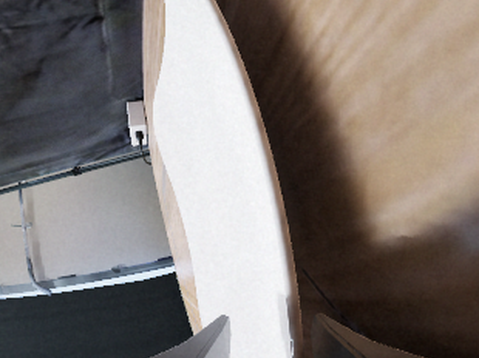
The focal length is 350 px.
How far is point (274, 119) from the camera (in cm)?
12.0
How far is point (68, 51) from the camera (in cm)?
58.9
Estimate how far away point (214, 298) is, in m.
0.226
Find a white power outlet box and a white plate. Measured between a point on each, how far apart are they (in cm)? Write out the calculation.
White power outlet box: at (138, 125), depth: about 84.5 cm
White plate: at (241, 219), depth: about 15.6 cm
Offset across the image: about 30.7 cm
Depth offset = 84.5 - 15.6 = 68.9 cm
Straight-line distance = sqrt(offset across the image^2 + depth offset^2) = sqrt(30.7^2 + 68.9^2) = 75.4 cm
